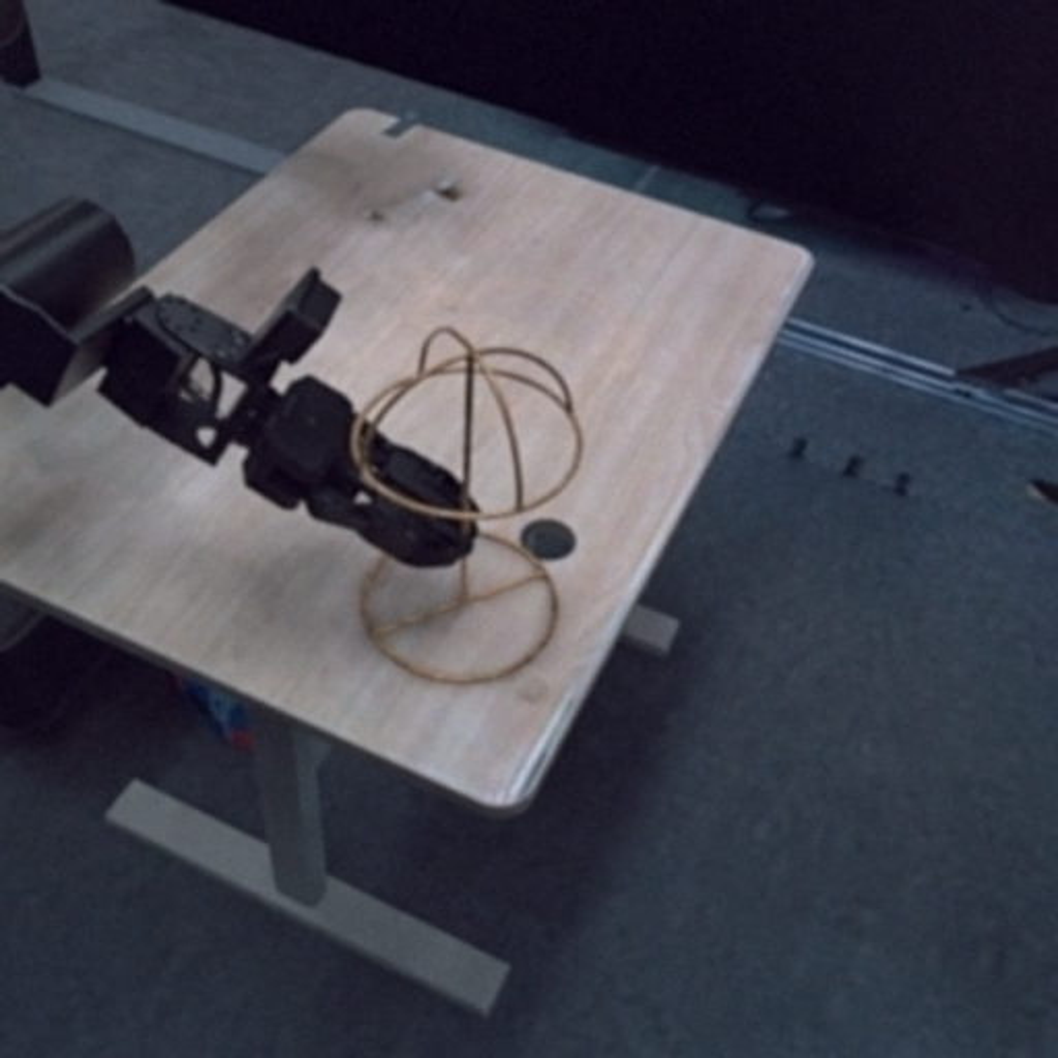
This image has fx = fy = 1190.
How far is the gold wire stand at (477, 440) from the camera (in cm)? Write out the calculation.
Real size ≈ 12.1 cm
Edge pixels: (407, 378), (547, 501)
Size in pixels = sqrt((547 - 407)^2 + (501 - 378)^2) = 186 px
Distance = focal length * real size / size in pixels = 1190 * 12.1 / 186 = 77.4 cm
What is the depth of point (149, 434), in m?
1.053
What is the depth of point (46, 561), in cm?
94.7
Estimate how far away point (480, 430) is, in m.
1.091
